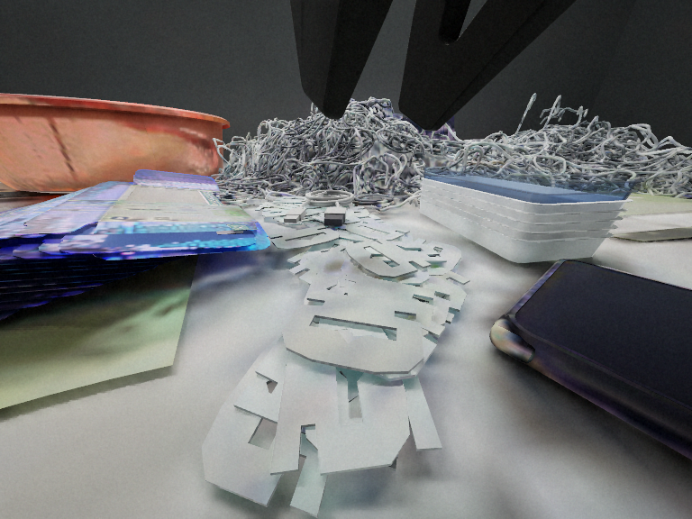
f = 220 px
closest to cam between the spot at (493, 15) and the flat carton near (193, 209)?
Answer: The spot at (493, 15).
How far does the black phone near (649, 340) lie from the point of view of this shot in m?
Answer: 0.061 metres.
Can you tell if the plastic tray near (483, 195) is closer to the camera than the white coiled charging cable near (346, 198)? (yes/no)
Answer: Yes.
